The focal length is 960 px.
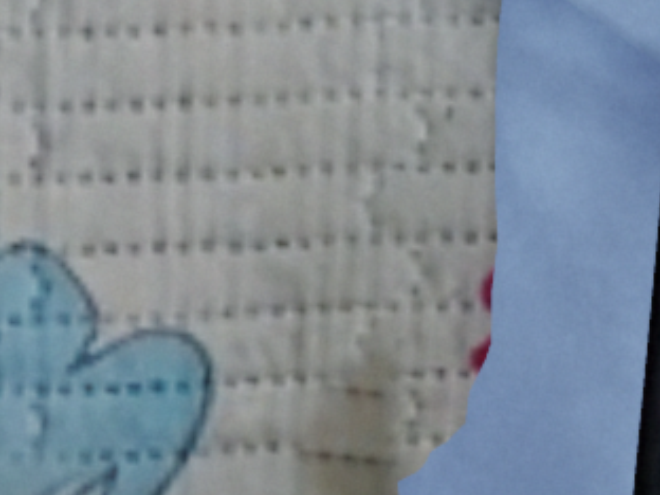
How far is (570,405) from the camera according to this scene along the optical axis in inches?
6.43

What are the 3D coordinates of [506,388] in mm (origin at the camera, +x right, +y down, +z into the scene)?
(31, 25, 167)

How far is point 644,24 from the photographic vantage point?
0.499ft

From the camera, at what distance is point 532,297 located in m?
0.164

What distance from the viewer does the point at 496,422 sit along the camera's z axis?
6.58 inches

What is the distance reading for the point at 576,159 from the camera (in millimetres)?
161

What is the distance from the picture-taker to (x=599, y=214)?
16.0 centimetres

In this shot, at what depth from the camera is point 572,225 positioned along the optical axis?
0.162 m

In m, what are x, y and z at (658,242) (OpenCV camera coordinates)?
(0.055, -0.001, 0.157)

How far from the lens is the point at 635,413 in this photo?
6.29 inches

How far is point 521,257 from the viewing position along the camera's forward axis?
16.5 cm

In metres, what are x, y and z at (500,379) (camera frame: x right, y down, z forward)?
(0.030, 0.023, 0.167)
